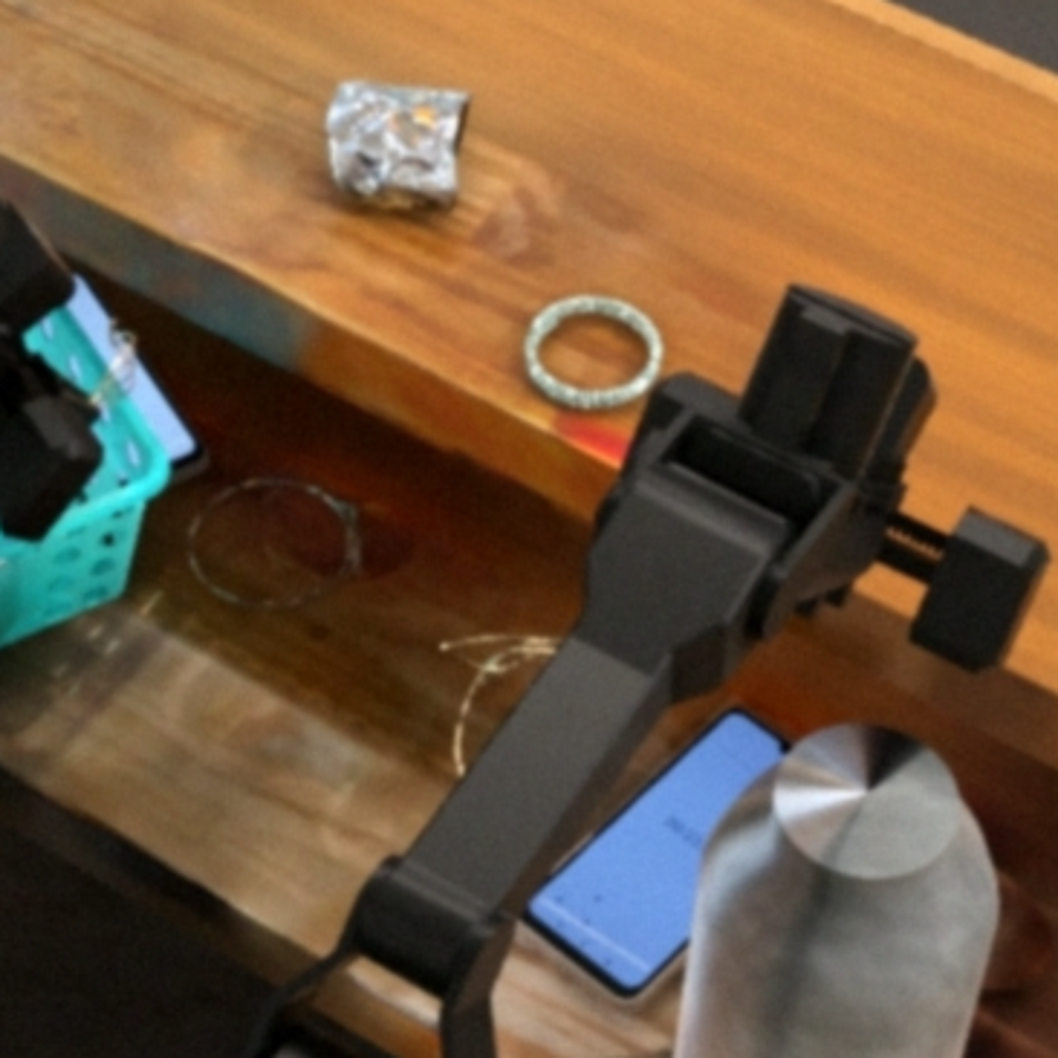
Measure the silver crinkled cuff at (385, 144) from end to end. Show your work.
Real span ≈ 6.7 cm
Edge pixels: (326, 137), (456, 153)
Span in pixels = √((456 - 326)² + (153 - 137)²) = 131 px
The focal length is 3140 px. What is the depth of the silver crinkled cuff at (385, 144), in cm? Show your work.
Depth = focal length × real span / span in pixels = 3140 × 6.7 / 131 = 160.6 cm
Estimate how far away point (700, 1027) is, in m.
1.432
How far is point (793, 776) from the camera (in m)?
1.353
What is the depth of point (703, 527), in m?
1.177
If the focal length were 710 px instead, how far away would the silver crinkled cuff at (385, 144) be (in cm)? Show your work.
Depth = focal length × real span / span in pixels = 710 × 6.7 / 131 = 36.3 cm
